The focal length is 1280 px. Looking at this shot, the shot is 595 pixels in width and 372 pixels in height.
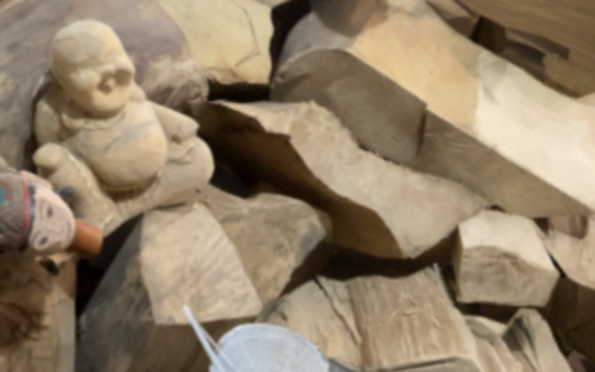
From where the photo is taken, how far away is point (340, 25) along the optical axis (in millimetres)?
1311

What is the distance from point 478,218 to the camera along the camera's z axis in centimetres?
124.2

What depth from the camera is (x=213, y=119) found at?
1.264 meters

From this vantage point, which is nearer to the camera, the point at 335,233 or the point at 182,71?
the point at 182,71

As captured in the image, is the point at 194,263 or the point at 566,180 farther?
the point at 566,180

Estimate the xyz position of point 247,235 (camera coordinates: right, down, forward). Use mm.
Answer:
(-47, 47, 1201)

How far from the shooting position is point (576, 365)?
4.789ft

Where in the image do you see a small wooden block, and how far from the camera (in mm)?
(519, 277), 1182 mm

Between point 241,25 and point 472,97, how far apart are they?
0.244 m

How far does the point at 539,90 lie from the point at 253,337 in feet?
1.742

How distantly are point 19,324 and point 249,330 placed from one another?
0.621ft

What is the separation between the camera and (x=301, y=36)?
1323mm

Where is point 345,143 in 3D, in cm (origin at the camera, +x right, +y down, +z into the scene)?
(4.6, -4.0, 120.9)

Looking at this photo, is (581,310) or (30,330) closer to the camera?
(30,330)

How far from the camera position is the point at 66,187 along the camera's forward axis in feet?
3.365

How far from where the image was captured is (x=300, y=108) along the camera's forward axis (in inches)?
47.65

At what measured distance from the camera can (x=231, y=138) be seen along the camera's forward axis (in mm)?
1283

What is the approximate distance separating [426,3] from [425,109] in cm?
14.7
